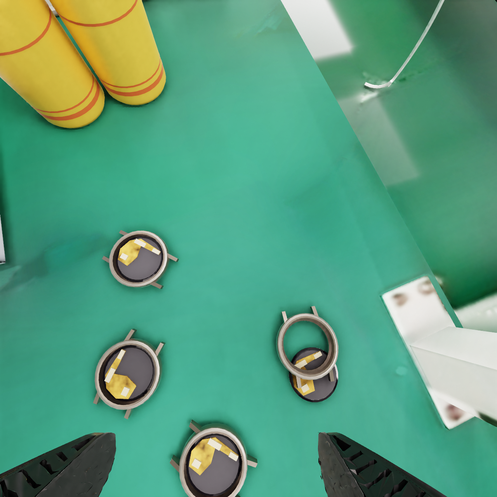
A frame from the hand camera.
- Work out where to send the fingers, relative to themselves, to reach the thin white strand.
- Getting the fingertips onto the thin white strand requires moving 14.3 centimetres to the right, 20.8 centimetres up and 15.3 centimetres forward.
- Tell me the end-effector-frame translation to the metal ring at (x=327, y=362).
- The TCP reaches the metal ring at (x=327, y=362) after a tool-frame translation of 6.6 centimetres to the right, 3.1 centimetres down and 9.4 centimetres forward.
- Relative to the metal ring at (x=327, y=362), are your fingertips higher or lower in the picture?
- The fingertips are lower in the picture.
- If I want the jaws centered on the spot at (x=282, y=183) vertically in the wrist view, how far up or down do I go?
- Measured in the wrist cam image, the spot at (x=282, y=183)'s vertical distance from the end effector's aim line is 10.9 centimetres up.
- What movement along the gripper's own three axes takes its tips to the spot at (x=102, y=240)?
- In gripper coordinates, the offset from the fingertips to the spot at (x=102, y=240) is 11.0 centimetres to the left, 5.7 centimetres up and 11.6 centimetres forward.
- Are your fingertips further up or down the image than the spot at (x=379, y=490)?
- The fingertips are further up in the image.
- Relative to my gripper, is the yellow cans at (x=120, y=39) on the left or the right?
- To line up with the yellow cans at (x=120, y=39), the gripper must shift left.
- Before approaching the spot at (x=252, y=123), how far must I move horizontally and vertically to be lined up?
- To line the gripper up with the spot at (x=252, y=123), it should move 1.3 centimetres to the right and 16.9 centimetres up.
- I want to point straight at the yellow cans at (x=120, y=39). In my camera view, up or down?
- To point right at the yellow cans at (x=120, y=39), the image-frame shift for the gripper is up.
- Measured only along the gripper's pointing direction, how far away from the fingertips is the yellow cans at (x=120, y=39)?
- Looking down the gripper's axis, the fingertips are behind the yellow cans at (x=120, y=39) by 9.6 centimetres.
